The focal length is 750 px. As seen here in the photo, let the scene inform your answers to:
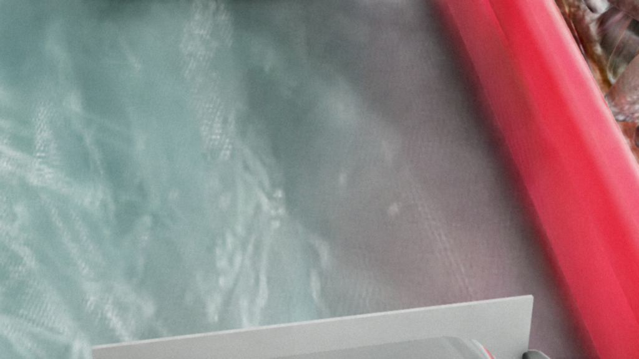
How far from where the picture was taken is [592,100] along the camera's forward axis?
0.692ft

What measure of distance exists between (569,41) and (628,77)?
1.50 inches

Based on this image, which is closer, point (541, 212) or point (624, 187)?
point (624, 187)

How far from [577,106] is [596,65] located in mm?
73

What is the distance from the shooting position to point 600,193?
201 millimetres

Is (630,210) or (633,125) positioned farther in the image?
(633,125)

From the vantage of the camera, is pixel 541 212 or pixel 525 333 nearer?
pixel 525 333

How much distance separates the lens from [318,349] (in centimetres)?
9.9

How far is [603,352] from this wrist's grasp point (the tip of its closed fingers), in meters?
0.152

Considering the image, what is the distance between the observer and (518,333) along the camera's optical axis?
106 mm

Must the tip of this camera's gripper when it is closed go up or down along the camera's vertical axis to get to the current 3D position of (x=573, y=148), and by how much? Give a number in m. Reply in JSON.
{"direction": "up", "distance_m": 0.039}

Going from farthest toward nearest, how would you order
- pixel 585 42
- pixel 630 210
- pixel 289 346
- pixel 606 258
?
1. pixel 585 42
2. pixel 606 258
3. pixel 630 210
4. pixel 289 346

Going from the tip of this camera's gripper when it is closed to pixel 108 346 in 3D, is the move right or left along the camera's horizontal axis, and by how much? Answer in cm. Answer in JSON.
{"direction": "left", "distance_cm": 2.7}

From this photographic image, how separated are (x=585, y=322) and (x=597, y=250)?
0.028 metres

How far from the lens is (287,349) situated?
9.8 centimetres

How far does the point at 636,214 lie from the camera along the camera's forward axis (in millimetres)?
195

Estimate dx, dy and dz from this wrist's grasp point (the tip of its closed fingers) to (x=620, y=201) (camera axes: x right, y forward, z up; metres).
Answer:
(0.078, 0.083, 0.025)

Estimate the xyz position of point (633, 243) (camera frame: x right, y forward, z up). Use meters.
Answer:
(0.081, 0.193, -0.016)

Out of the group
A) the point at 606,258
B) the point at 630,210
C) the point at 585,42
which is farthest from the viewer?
the point at 585,42

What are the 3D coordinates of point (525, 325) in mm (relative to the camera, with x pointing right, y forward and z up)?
(29, 105, -21)

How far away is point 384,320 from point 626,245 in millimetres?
118

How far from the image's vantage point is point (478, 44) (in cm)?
27.9

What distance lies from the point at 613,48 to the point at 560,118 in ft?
0.256

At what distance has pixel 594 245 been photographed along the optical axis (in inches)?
9.02

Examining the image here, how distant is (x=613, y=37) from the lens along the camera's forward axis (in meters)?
0.272

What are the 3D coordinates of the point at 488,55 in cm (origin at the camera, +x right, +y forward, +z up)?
(6.1, 27.3, 4.5)
